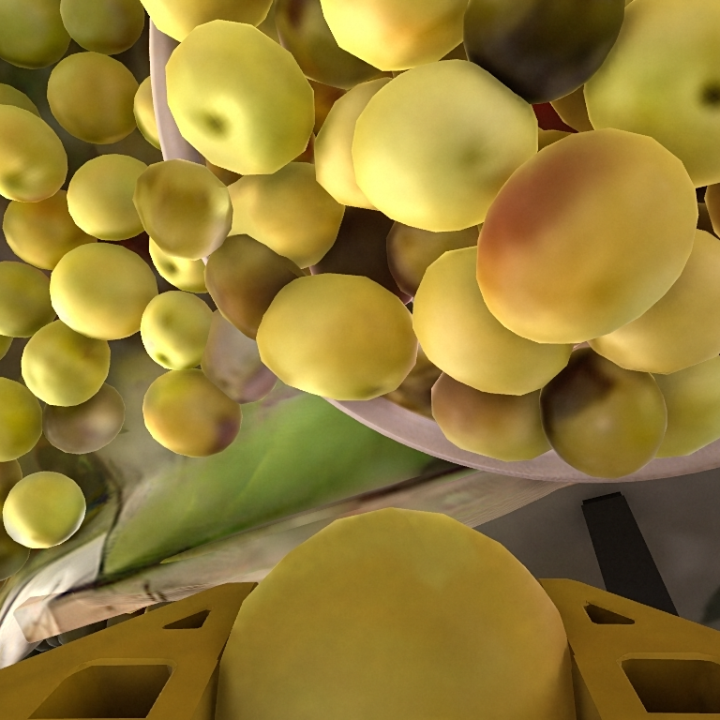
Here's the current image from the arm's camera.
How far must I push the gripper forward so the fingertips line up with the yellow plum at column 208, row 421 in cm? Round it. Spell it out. seventeen centimetres
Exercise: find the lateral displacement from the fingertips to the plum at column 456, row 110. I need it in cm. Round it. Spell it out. right: one centimetre
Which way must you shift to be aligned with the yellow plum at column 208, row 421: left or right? left
